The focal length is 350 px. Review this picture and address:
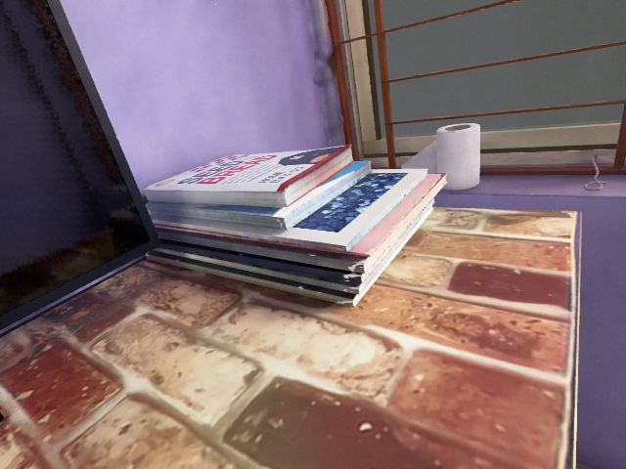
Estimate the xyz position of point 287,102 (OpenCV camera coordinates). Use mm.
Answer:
(-49, -252, 665)

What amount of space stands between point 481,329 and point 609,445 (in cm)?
69.9

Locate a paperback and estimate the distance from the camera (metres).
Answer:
[292,173], 0.357 metres

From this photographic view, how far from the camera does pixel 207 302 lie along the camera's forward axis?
0.327 metres

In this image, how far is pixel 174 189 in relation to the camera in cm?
40.7

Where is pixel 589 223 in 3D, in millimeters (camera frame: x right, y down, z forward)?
(410, -17, 519)

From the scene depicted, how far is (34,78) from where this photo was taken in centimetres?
27.1

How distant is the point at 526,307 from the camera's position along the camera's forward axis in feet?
0.806

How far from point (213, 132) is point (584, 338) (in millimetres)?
702

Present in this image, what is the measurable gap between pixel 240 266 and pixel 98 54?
0.295 metres

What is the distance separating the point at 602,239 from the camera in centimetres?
52.0

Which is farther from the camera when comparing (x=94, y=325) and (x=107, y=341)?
(x=94, y=325)

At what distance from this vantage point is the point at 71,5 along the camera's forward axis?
0.372 metres

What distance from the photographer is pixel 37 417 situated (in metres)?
0.235

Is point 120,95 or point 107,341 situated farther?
point 120,95

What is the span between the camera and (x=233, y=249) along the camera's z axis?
349 mm

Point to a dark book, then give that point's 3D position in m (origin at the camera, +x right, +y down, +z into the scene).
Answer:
[341,273], at (0.023, 0.031, 0.281)

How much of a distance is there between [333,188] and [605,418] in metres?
0.698

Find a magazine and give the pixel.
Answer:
(360,212)

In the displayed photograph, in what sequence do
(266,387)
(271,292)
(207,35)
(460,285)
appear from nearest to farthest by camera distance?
1. (266,387)
2. (460,285)
3. (271,292)
4. (207,35)
